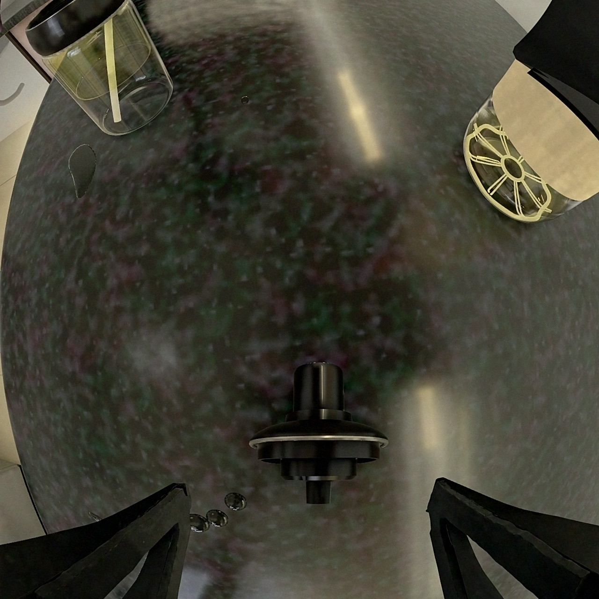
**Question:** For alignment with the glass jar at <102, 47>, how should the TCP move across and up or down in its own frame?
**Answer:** left by 0.104 m / up by 0.191 m

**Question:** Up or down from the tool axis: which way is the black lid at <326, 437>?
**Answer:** up

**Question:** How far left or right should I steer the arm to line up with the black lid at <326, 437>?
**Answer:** right by 0.005 m

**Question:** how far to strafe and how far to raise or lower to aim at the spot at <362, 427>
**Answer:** right by 0.018 m / up by 0.019 m

